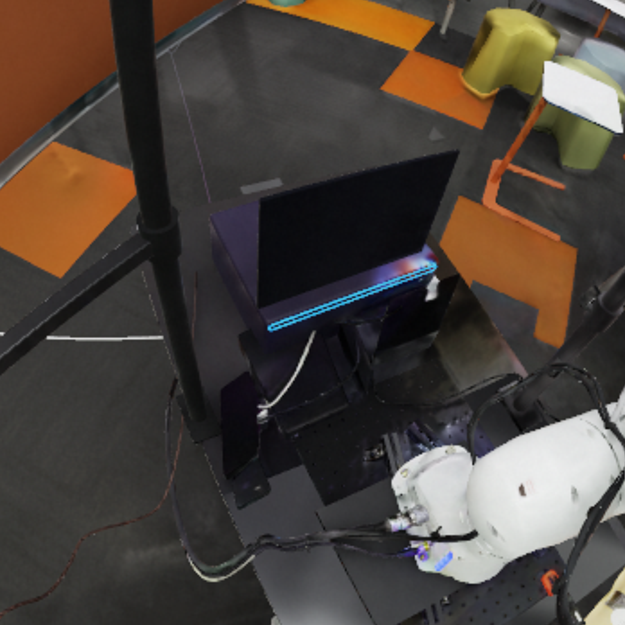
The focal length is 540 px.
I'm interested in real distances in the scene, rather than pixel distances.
Find the distance between the spot at x=437, y=379 and the spot at x=413, y=343. Tell me briefly.
=> About 77 mm, straight-line.
Is the spot at x=85, y=561 nearer to the camera than the spot at x=609, y=600, or the other way round? Tell me briefly.
=> I'd say the spot at x=609, y=600.
Could you estimate how much farther the spot at x=0, y=453 is from the camera than the spot at x=413, y=343? Tell me briefly.
=> That's about 545 mm.
In this picture, how far from the camera is the spot at x=401, y=318? Tell me briefly.
=> It's about 935 mm away.
I want to know how far the spot at x=437, y=379 is from the camera. Tell me briefly.
=> Approximately 930 mm.
Does the spot at x=144, y=65 fall at a range of less than 500 mm from the camera? Reply YES or NO.
=> YES
What's the 3D distance the spot at x=0, y=453 to the spot at x=609, y=600? Tell me briefly.
=> Looks like 1684 mm.
